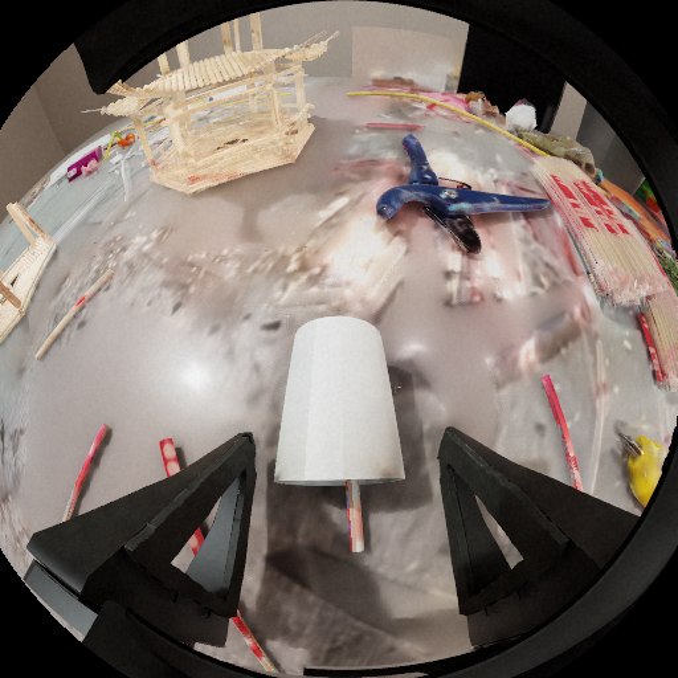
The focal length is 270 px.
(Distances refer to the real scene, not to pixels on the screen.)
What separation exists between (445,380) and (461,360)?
0.047 ft

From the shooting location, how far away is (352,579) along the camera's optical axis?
0.264 feet

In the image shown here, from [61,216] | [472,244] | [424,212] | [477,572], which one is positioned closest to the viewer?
[477,572]

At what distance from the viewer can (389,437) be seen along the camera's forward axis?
82mm

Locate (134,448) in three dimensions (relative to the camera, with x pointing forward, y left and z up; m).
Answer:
(0.103, 0.103, -0.055)

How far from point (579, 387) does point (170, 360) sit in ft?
0.76

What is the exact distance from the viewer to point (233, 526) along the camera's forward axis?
7.0cm

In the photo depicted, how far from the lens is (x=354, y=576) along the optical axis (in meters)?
0.08

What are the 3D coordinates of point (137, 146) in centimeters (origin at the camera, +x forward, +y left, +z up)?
(33.2, 38.8, 37.1)

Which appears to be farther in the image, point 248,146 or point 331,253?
point 248,146

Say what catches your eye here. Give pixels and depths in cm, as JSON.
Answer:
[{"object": "beige stick pavilion model", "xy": [186, 163], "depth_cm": 17.8}, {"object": "white cup", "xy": [314, 444], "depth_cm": 7.4}, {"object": "thin stick", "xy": [356, 547], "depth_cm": 8.2}]

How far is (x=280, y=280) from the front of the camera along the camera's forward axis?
15.0 cm

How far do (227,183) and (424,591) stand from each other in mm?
312

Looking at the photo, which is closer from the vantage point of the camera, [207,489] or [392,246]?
[207,489]

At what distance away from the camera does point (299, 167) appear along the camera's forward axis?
0.707ft

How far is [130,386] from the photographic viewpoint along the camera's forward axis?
0.390ft

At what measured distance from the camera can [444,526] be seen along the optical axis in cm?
9.0

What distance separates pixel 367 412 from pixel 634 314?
266 mm
